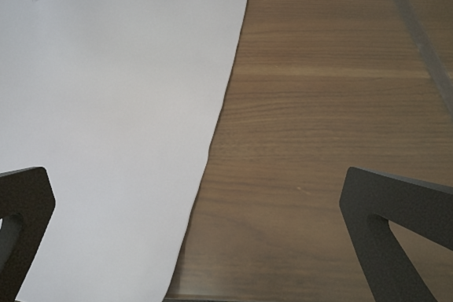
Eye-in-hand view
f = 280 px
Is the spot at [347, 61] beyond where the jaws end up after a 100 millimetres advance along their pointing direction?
Yes.
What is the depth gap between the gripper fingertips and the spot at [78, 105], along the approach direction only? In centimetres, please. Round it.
Roughly 19 centimetres.
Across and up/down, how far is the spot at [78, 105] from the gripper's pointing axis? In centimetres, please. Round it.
12 centimetres left / 4 centimetres down.
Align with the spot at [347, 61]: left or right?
Right.
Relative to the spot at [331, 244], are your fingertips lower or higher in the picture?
Higher.
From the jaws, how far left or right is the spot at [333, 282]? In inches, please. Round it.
4 inches right.
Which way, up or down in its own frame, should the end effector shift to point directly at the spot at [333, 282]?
Down.
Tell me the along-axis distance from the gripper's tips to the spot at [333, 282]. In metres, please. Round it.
Roughly 0.06 metres.
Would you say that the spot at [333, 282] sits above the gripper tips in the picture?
No.
